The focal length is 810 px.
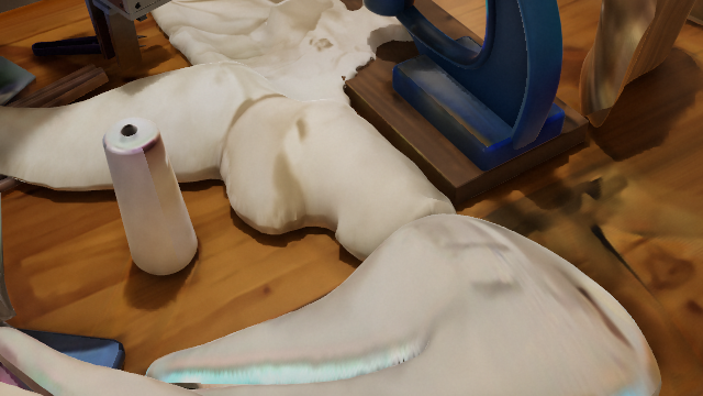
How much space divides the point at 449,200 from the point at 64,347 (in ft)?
0.94

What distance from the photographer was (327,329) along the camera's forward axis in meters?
0.51

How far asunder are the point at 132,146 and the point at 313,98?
0.21m

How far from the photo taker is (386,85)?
0.69m

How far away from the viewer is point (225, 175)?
0.62 metres

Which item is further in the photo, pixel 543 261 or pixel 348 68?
pixel 348 68

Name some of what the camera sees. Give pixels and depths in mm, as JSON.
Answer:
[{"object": "white thread cone", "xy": [156, 189], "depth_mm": 526}]

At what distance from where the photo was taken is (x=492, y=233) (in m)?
0.53

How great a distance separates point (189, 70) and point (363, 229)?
216 millimetres

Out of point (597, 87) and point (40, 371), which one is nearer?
point (40, 371)

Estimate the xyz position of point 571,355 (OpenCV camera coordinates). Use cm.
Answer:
(13.0, 9.3, 47.7)

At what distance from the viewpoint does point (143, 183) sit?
51.8 cm

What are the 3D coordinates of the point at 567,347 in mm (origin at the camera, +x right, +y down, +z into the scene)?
(128, 89, 480)

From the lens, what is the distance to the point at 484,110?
2.071 feet

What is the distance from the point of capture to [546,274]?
513 mm

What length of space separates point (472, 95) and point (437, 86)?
3.0cm

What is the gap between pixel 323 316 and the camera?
20.34 inches

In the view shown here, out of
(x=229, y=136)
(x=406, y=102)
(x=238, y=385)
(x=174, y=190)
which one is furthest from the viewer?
(x=406, y=102)
